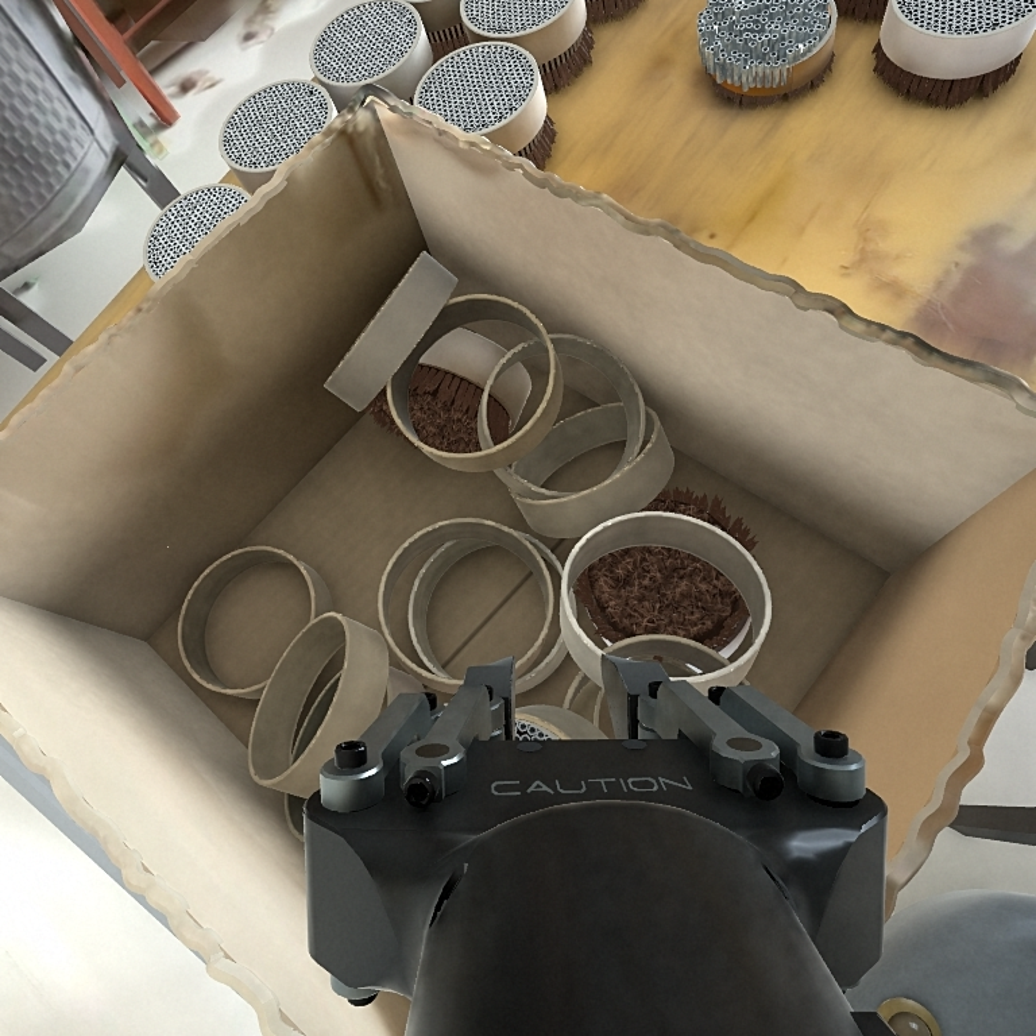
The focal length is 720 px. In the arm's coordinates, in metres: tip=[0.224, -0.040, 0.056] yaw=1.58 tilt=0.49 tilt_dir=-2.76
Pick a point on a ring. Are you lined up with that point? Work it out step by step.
Ring: at (626, 484)
Where the gripper would land: (592, 701)
Error right in the image ≈ 0.023 m
Error up in the image ≈ 0.105 m
Image right, in the arm's axes = (cos(yaw), sin(yaw)) = (cos(1.58), sin(1.58)) = (-0.009, 1.000)
Image up, in the arm's axes = (-sin(yaw), cos(yaw)) = (-1.000, -0.009)
Move = error right × image right + error up × image up = 0.023 × (-0.009, 1.000) + 0.105 × (-1.000, -0.009) = (-0.105, 0.022) m
New position = tip + move = (0.224, -0.040) + (-0.105, 0.022) = (0.119, -0.018) m
Distance to move = √((-0.105)² + 0.022²) = 0.107 m
Lined up (within 0.02 m)? 0.107 ≥ 0.02, so no
